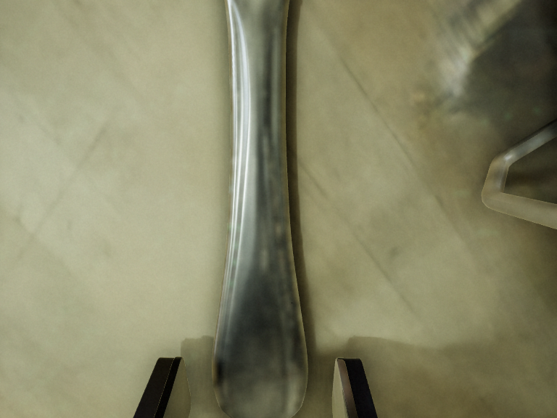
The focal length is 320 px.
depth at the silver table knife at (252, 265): 3.3 inches
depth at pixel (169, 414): 3.0 inches
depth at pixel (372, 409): 2.9 inches
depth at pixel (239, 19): 2.8 inches
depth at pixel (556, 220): 2.0 inches
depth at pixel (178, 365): 3.4 inches
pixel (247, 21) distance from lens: 2.8 inches
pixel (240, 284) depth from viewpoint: 3.4 inches
